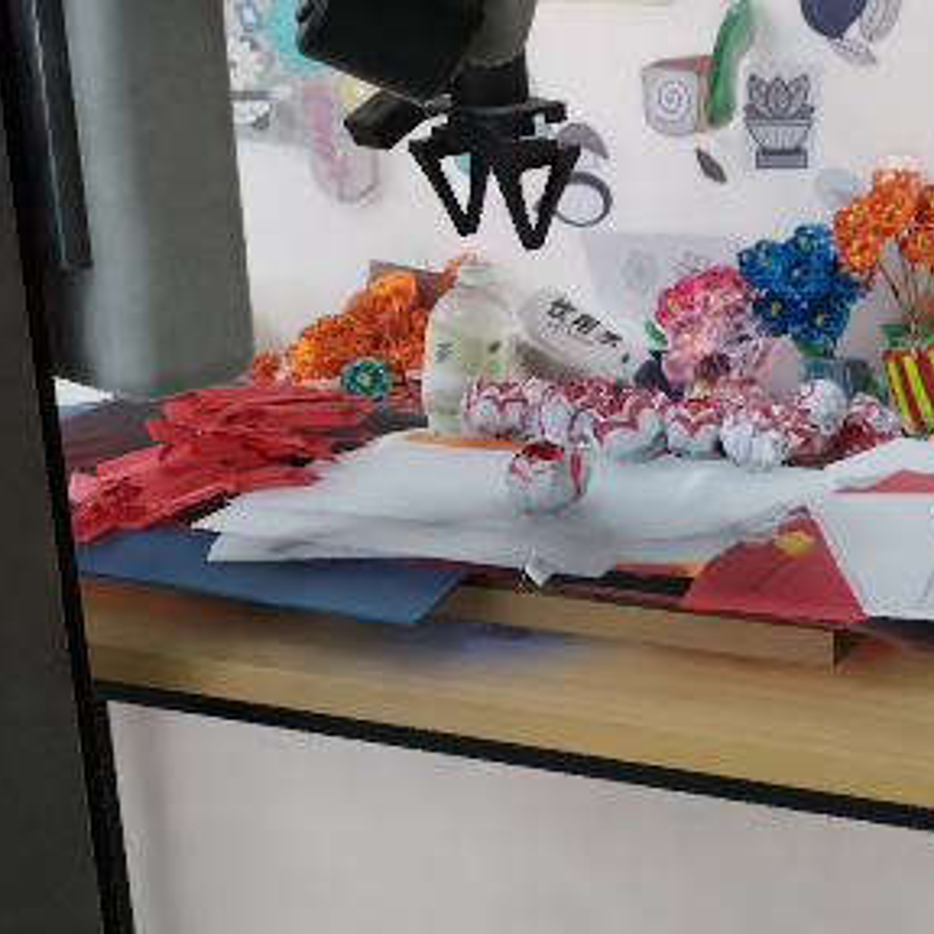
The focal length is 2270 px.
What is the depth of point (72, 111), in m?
1.239
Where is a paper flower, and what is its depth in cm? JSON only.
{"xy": [494, 400], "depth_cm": 164.8}
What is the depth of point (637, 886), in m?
2.064
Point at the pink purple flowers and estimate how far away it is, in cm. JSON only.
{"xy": [741, 325], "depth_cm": 172.8}
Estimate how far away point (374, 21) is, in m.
0.933
